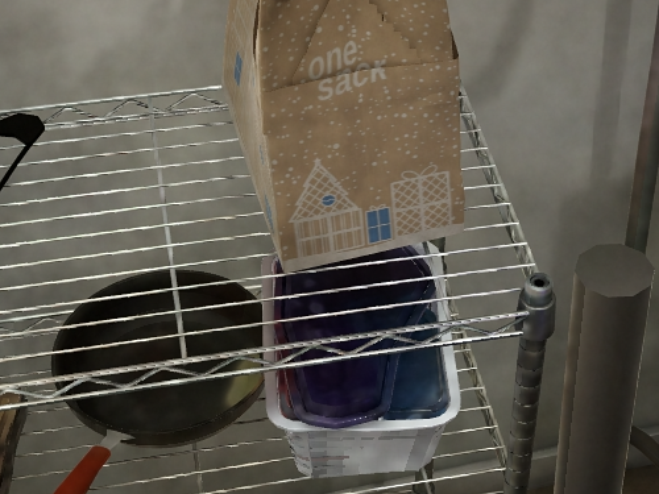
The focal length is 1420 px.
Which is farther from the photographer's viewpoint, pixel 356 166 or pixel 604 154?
pixel 604 154

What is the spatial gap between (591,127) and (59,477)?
3.013ft

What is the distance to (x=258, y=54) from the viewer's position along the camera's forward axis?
3.802 feet

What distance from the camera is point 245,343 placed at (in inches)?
65.41

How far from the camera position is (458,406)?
144.7 cm

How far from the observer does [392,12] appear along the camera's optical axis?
1.174 metres

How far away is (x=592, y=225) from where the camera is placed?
198.9 centimetres

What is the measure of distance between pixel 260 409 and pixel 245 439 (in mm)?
67

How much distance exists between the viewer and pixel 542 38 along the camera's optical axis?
1.749 metres

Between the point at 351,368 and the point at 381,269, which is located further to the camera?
the point at 381,269

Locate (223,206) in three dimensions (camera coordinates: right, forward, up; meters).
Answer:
(-0.135, 1.815, 0.052)

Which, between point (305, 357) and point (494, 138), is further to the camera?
point (494, 138)

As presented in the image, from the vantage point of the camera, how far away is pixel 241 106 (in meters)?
1.441

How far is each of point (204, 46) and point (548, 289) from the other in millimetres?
581

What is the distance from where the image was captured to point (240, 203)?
181.8 cm

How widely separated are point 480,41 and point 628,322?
1.294m

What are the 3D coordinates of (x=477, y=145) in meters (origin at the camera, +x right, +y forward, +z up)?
(0.157, 1.495, 0.108)
